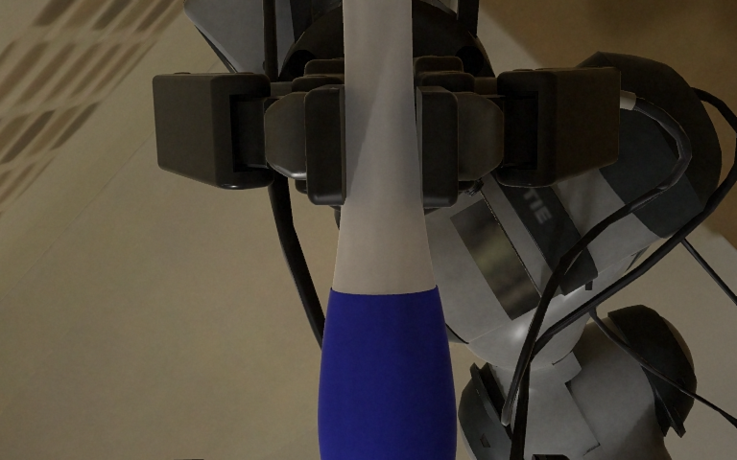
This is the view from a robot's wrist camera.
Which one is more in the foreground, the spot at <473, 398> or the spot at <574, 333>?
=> spot at <574, 333>
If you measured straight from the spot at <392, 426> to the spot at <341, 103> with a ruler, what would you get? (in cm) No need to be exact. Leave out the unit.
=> 6
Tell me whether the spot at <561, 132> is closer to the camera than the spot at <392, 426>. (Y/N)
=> N.
